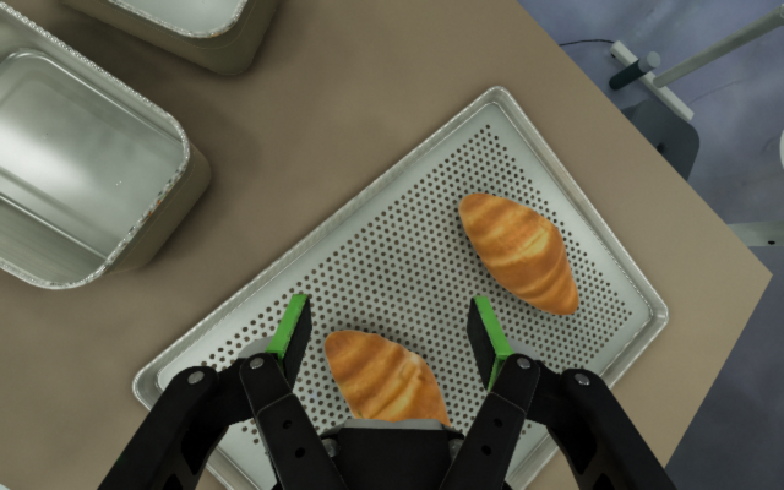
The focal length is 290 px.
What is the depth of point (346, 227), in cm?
25.9
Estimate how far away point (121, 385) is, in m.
0.226
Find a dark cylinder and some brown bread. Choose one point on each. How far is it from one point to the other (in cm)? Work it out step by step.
Dark cylinder: pixel (616, 85), depth ≈ 135.3 cm
Brown bread: pixel (520, 238), depth ≈ 24.1 cm
Gap in the image plane ≈ 120.4 cm
Depth gap = 135.3 - 24.1 = 111.2 cm
Distance = sqrt(gap in the image plane^2 + depth gap^2) = sqrt(120.4^2 + 111.2^2) = 163.9 cm
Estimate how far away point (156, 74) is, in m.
0.238
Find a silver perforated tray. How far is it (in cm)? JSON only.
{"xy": [244, 310], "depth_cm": 24.2}
